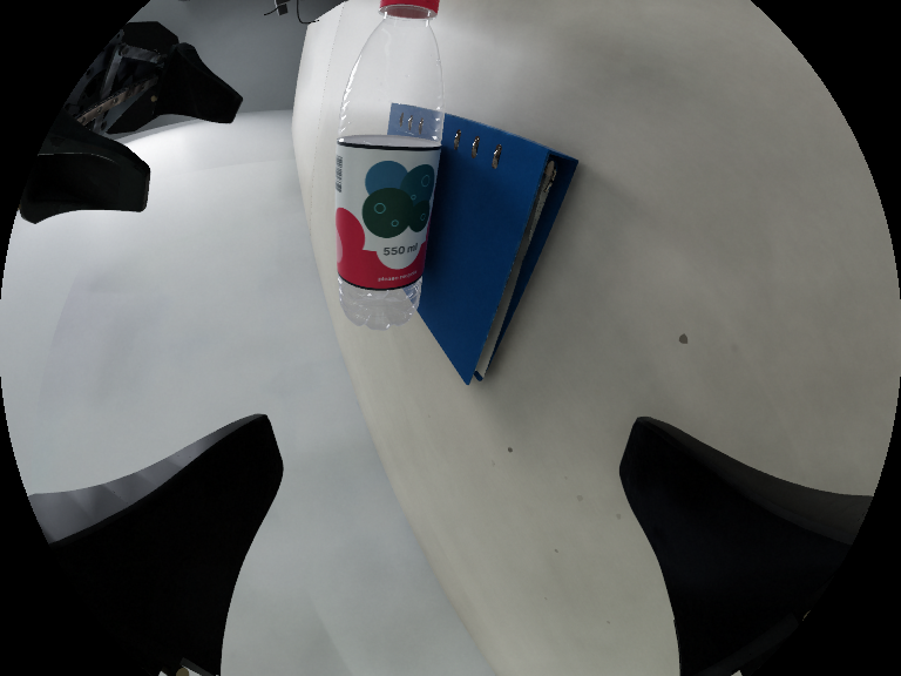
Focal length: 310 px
Query: How far in the gripper's pointing direction does the water bottle at (392,112) lie beyond the fingertips?
Options: 8.7 centimeters | 5.6 centimeters | 13.7 centimeters | 3.5 centimeters
Result: 8.7 centimeters
Query: by how far is the water bottle at (392,112) above or below the gripper axis in the wrist cam image
Options: down 11.9 centimeters | up 11.9 centimeters
Result: up 11.9 centimeters
Query: offset fingertips→the surface at (617,46), gripper frame, all three axes
Options: right 7.0 centimeters, up 14.6 centimeters, forward 4.8 centimeters | left 7.0 centimeters, up 14.6 centimeters, forward 4.8 centimeters | left 7.0 centimeters, down 14.6 centimeters, forward 4.8 centimeters | right 7.0 centimeters, down 14.6 centimeters, forward 4.8 centimeters
Result: right 7.0 centimeters, up 14.6 centimeters, forward 4.8 centimeters
